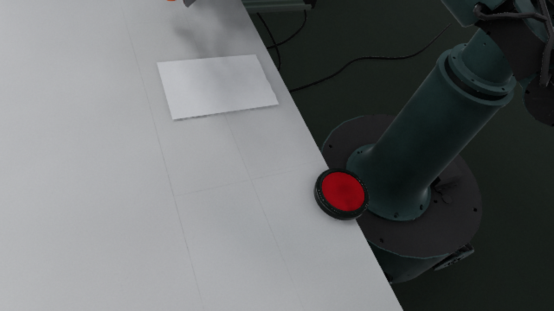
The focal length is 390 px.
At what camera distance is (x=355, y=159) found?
43.45 inches

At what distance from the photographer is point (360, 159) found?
3.560 feet

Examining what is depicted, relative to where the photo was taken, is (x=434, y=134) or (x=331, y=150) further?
(x=331, y=150)

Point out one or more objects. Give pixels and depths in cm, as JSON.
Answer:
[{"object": "white paper sheet", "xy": [214, 83], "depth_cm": 55.0}]

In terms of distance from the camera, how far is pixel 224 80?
558 millimetres

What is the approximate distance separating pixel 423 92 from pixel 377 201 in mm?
327

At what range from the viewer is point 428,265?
1.061 meters

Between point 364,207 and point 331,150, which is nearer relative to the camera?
point 364,207

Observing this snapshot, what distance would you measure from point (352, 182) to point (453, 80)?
398 millimetres

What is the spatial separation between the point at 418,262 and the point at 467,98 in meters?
0.466

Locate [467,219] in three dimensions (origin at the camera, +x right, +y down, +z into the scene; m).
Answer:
(0.527, 0.178, 1.087)

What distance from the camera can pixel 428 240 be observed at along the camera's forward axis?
102.1 centimetres

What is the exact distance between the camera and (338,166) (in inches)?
43.28

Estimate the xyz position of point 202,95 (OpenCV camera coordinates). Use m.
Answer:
(-0.100, -0.081, 0.533)

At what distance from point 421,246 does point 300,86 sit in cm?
84.4

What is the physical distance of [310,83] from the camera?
1.641 meters

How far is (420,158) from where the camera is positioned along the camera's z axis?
0.884m

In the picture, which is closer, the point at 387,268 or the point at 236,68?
the point at 236,68
